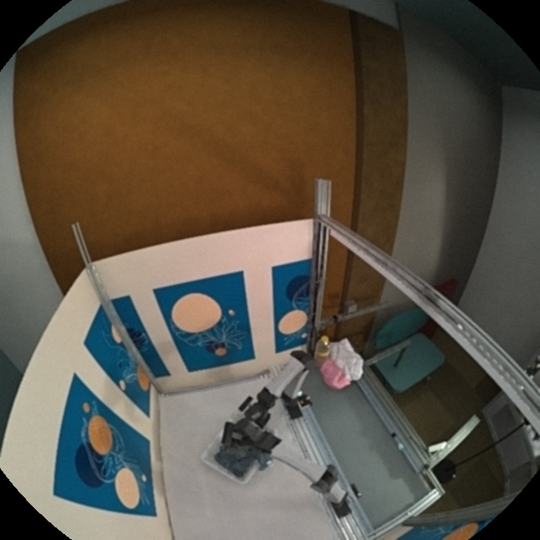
In this image, the depth of the white plastic basket at pixel (x=206, y=452) is roughly 823mm.
In this image, the depth of the bottle at pixel (x=324, y=353) is roughly 1278mm.
Between the point at (x=163, y=80) and the pink cloth at pixel (x=332, y=379), the nearer to the camera turns out to be the point at (x=163, y=80).
Along the camera's viewing axis, the point at (x=147, y=368) is 1100mm out.
Looking through the camera, the point at (x=136, y=480) is about 535mm away.
The camera is separated from the point at (x=167, y=124) by 702mm.
The camera's distance to the point at (x=407, y=224) comes out to 1321mm.
